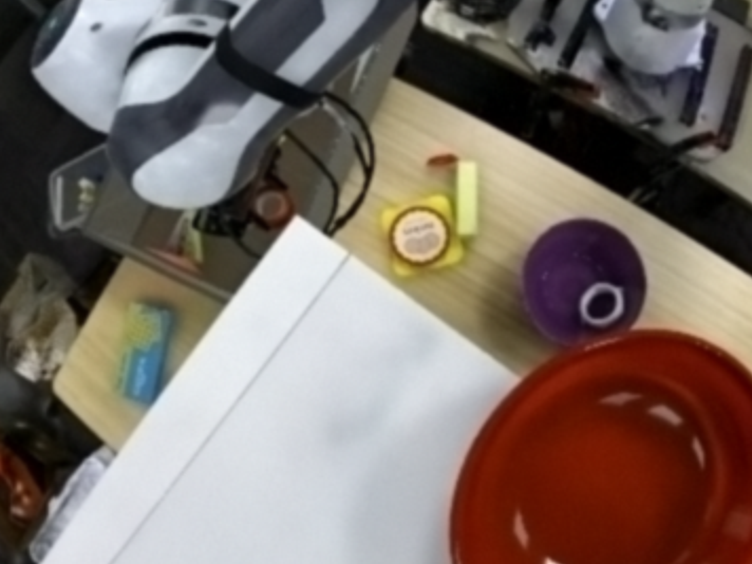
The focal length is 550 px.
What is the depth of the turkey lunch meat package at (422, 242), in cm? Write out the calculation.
Actual span ≈ 9.3 cm
Opposite edges: (412, 202), (430, 269)
Span in pixels = √((430 - 412)² + (269 - 202)²) = 69 px
Depth = focal length × actual span / span in pixels = 550 × 9.3 / 69 = 74.1 cm
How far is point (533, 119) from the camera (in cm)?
91.1
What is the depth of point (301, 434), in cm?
26.6
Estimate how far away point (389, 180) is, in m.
0.732
